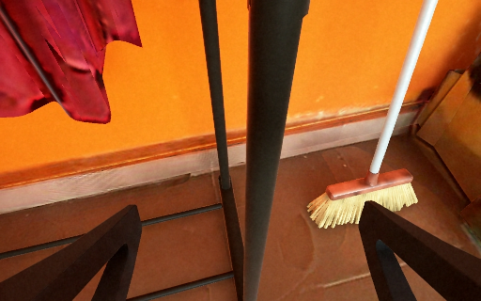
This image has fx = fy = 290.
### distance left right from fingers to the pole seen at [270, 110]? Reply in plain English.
It comes to 1.1 centimeters to the right.

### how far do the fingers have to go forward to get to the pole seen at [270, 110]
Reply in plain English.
Looks like 4.9 centimeters.

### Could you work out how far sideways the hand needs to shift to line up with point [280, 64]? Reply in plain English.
Roughly 1.4 centimeters to the right for point [280, 64].

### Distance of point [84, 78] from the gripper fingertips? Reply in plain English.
It measures 35.6 centimeters.

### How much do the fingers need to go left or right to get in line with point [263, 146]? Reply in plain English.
1.0 centimeters to the right, more or less.

